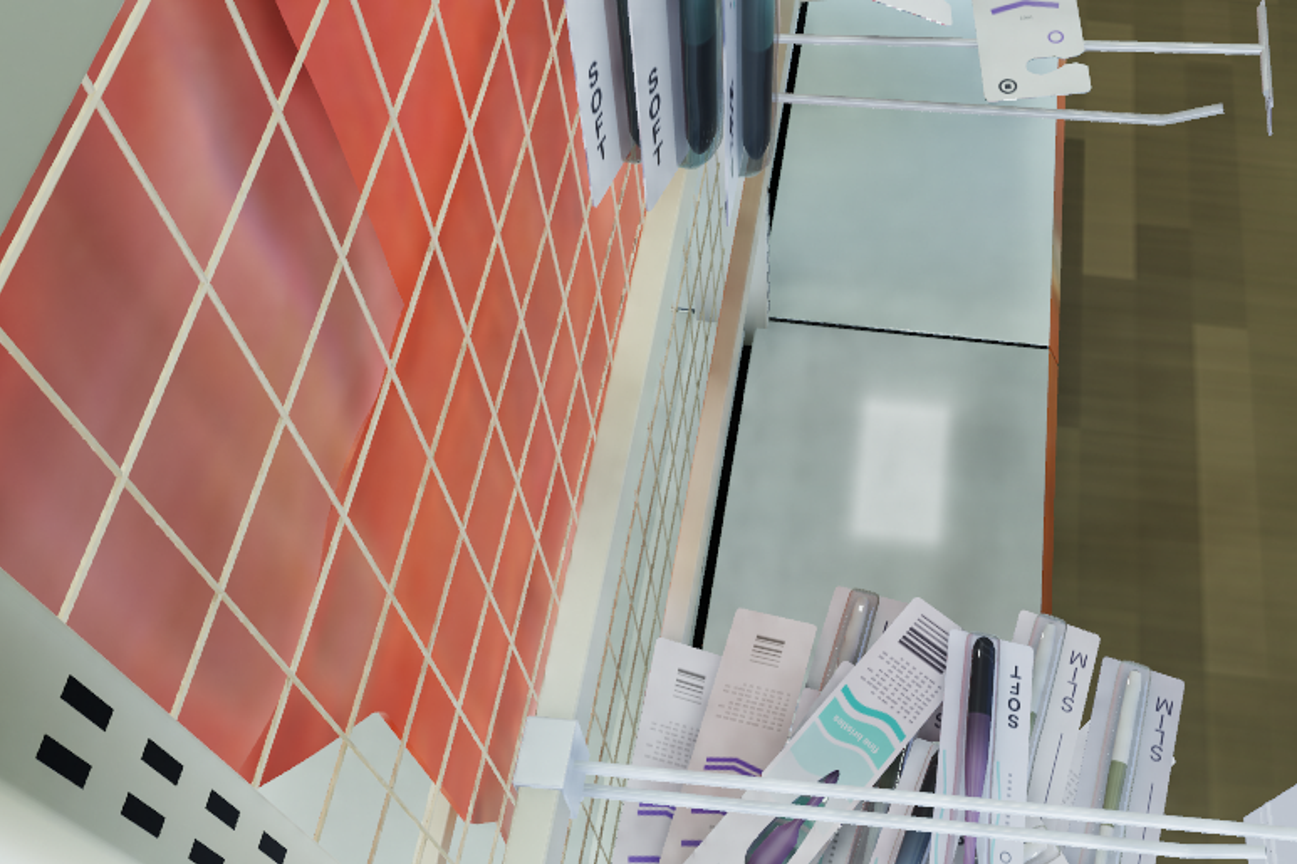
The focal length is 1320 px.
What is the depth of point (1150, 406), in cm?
168.0
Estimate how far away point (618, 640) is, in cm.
136.1
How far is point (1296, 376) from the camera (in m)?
1.708
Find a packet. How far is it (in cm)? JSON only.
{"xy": [868, 723], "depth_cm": 74.9}
